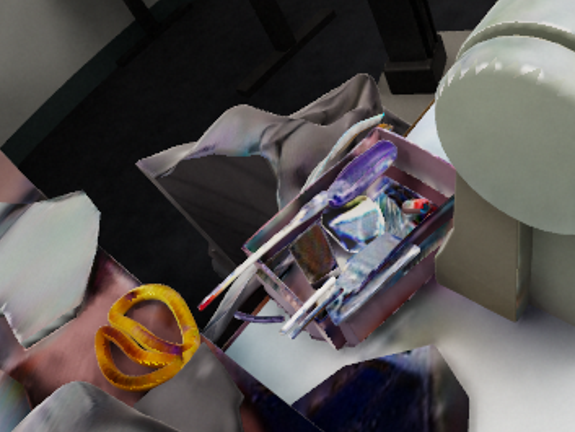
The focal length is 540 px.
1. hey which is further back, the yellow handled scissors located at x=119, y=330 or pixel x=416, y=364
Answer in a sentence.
That would be the yellow handled scissors located at x=119, y=330.
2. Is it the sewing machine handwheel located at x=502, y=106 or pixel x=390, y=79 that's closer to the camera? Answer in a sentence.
It's the sewing machine handwheel located at x=502, y=106.
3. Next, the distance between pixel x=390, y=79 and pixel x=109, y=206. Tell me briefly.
About 1147mm apart.
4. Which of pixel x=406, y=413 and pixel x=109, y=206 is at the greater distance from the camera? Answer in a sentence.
The farther one is pixel x=109, y=206.
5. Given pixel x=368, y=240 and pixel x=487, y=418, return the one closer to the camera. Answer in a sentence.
Pixel x=487, y=418 is the nearer one.
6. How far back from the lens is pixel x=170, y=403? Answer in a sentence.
Its depth is about 337mm.
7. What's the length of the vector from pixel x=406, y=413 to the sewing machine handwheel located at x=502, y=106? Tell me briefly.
Just about 208mm.
